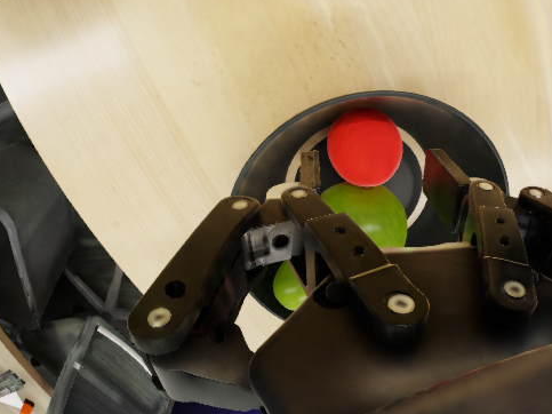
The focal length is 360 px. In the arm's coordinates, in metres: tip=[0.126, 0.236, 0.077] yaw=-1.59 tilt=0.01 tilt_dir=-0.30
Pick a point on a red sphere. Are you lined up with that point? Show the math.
Red sphere: pixel (360, 150)
Going straight down, the gripper lands at: (359, 146)
Error right in the picture ≈ 0.000 m
Error up in the picture ≈ -0.002 m
Picture right, in the arm's axes = (cos(yaw), sin(yaw)) = (cos(-1.59), sin(-1.59)) = (-0.019, -1.000)
Picture up, in the arm's axes = (-sin(yaw), cos(yaw)) = (1.000, -0.019)
Move = error right · picture right + error up · picture up = 0.000 · (-0.019, -1.000) + (-0.002) · (1.000, -0.019) = (-0.002, 0.000) m
New position = tip + move = (0.126, 0.236) + (-0.002, 0.000) = (0.124, 0.236) m
Distance to move = √((-0.002)² + 0.000²) = 0.002 m
Lined up (within 0.02 m)? 0.002 < 0.02, so yes
